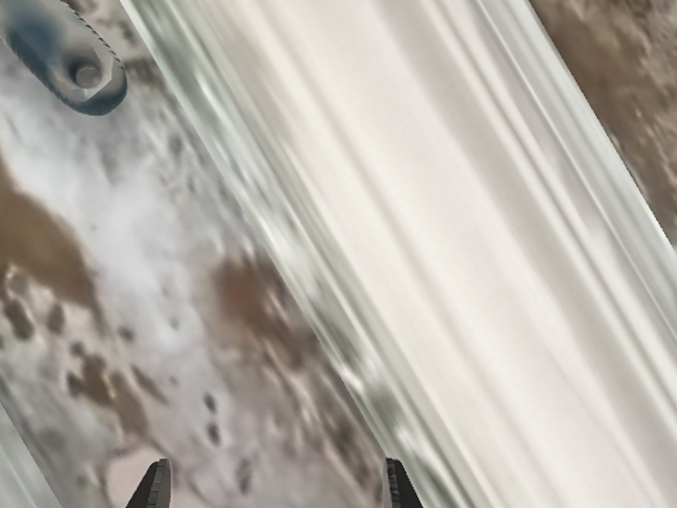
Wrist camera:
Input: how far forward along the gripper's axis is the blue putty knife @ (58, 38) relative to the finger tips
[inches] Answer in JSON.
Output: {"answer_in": 7.2}
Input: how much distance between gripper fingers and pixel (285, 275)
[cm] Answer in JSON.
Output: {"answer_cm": 16.2}
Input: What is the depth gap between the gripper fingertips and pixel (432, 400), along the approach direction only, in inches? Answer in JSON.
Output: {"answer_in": 4.5}
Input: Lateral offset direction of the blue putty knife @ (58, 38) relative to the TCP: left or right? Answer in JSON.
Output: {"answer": "left"}
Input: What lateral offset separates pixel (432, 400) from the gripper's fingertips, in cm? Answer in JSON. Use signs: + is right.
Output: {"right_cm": 4.8}
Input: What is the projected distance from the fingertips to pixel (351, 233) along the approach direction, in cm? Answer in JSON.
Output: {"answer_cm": 14.8}
